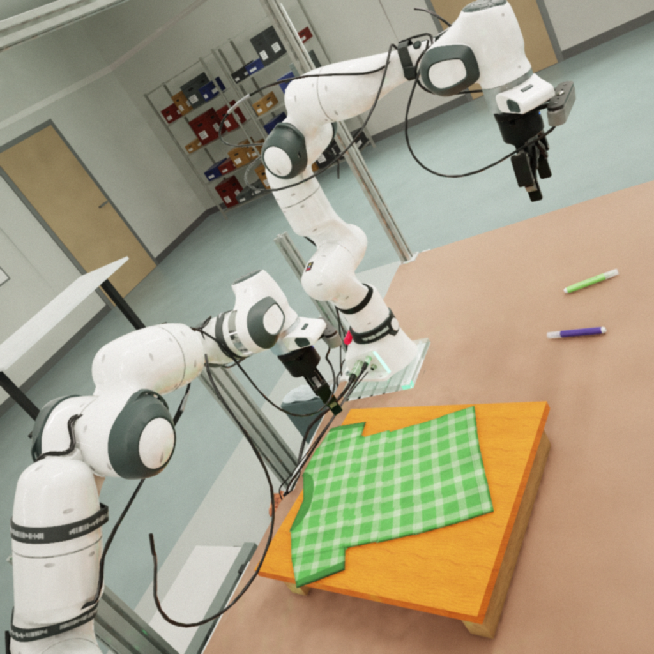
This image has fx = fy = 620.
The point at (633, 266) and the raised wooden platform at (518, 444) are 70.0 centimeters apart.
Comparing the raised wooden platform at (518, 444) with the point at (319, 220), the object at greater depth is the point at (319, 220).
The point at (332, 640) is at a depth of 111.4 centimeters.
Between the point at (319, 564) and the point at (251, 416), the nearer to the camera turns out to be the point at (319, 564).
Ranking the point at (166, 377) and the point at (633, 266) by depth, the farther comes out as the point at (633, 266).
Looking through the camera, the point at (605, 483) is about 108.5 centimeters away.
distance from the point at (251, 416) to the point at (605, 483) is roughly 100.2 centimeters
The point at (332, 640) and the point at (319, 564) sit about 13.6 centimeters from each other.
